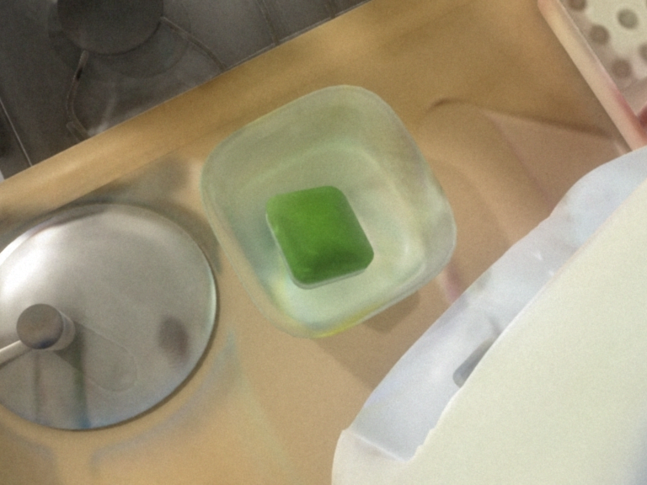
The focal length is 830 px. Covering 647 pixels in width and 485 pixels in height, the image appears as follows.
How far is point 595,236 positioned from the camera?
30.2 cm

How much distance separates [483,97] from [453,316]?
18.1 centimetres

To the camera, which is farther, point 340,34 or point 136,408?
point 340,34

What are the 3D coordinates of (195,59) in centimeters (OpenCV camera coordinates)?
(-10.7, -15.4, 69.5)

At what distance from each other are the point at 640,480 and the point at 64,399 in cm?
46.0

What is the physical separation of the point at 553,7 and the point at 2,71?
1.446ft

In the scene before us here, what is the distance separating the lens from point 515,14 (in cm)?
64.8

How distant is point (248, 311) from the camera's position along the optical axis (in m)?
0.59

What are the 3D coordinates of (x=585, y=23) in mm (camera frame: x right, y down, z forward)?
(198, -166, 624)

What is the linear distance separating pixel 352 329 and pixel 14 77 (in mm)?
349

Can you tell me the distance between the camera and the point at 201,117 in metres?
0.61

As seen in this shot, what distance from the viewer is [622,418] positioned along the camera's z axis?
19.1 centimetres

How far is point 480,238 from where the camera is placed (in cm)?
61.2

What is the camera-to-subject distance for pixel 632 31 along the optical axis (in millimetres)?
626

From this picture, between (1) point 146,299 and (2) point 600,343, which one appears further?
(1) point 146,299

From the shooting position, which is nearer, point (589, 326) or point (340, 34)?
point (589, 326)

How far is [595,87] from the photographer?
0.63 metres
